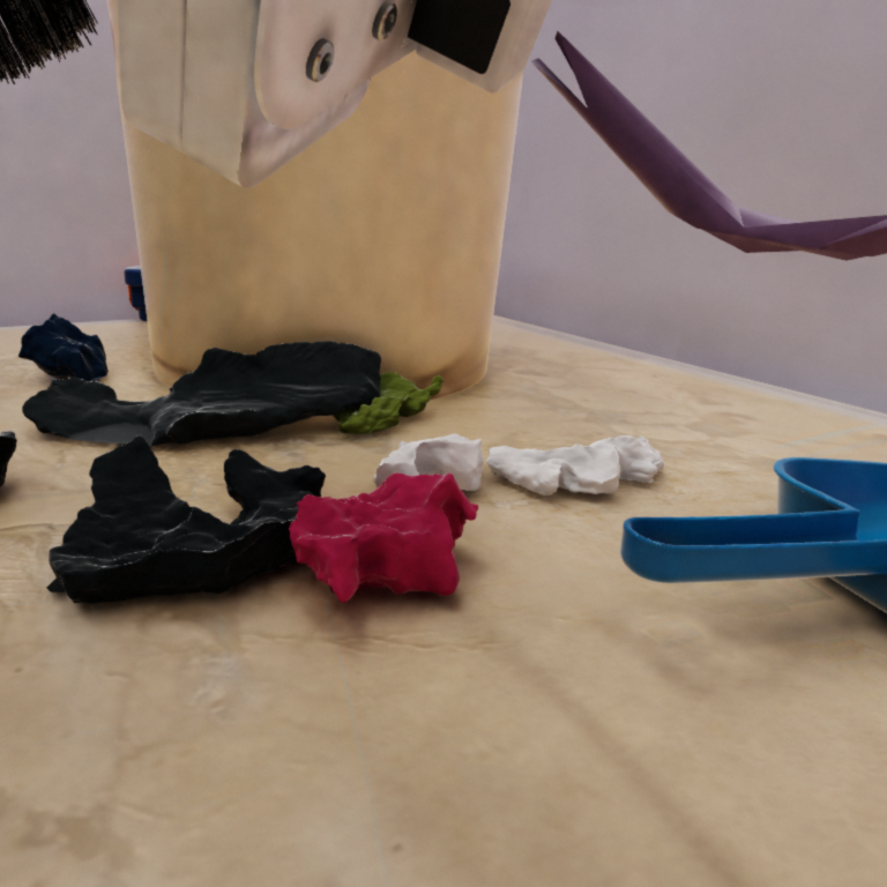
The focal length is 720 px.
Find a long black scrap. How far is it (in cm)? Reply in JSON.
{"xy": [91, 415], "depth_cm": 33.3}
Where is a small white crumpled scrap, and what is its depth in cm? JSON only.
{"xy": [544, 470], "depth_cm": 26.1}
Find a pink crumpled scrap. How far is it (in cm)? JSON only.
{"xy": [365, 542], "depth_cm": 18.8}
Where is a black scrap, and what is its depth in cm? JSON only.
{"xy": [105, 548], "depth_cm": 20.5}
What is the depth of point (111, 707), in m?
0.156
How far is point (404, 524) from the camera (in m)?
0.200
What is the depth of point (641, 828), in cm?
12.8
